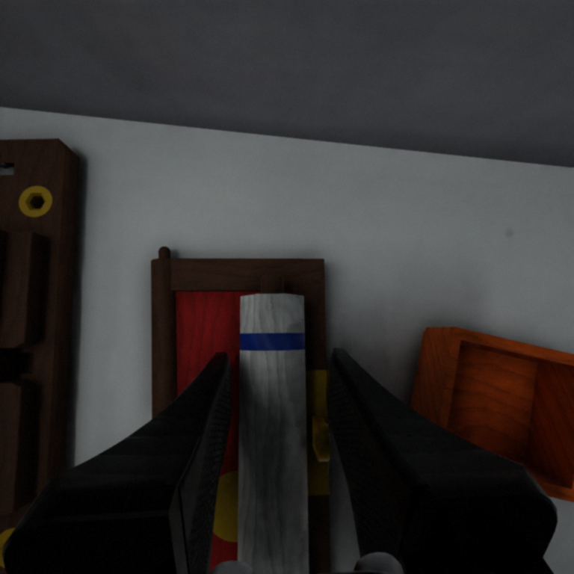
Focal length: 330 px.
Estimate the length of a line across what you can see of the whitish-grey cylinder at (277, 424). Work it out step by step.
Physical size: about 2.4 cm
Edge pixels: (239, 424), (306, 424)
Size in the image = 306 - 239 = 67 px
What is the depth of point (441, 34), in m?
0.106
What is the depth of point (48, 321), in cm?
13.4
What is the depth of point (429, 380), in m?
0.131
